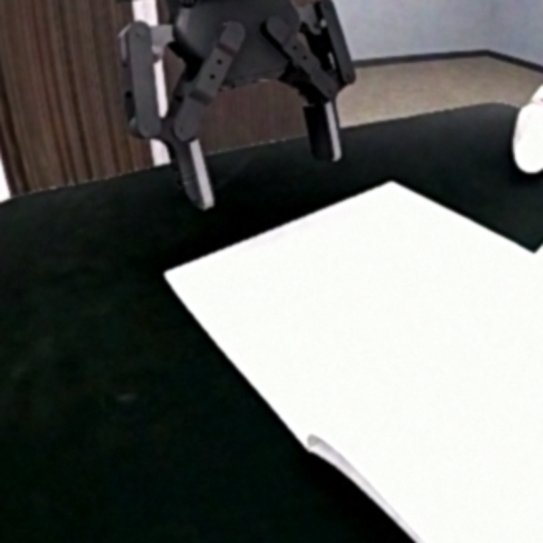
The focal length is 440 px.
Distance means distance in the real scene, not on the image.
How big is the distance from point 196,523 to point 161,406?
0.064 meters

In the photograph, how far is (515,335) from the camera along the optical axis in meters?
0.187

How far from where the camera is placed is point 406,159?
413 mm

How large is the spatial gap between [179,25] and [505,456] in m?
0.247

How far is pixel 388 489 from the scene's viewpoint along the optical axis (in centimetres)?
14.3

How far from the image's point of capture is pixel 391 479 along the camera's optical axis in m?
0.146

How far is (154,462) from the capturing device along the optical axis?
0.594 ft

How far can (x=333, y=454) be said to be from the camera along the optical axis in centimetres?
17.3

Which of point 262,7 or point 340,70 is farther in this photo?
point 340,70

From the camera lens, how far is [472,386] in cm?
17.1

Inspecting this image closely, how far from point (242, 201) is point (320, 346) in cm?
16.9

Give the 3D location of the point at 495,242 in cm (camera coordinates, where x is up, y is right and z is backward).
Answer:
(1.5, 16.4, -29.4)

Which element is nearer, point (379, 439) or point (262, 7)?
point (379, 439)

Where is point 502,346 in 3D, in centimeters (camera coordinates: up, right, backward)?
(-3.9, 10.5, -18.3)

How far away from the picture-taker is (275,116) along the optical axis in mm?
1108

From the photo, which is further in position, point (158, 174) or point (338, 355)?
point (158, 174)

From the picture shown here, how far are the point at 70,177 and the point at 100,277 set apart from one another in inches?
14.30

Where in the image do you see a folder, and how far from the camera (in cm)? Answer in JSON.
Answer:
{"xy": [533, 413], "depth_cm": 15.9}
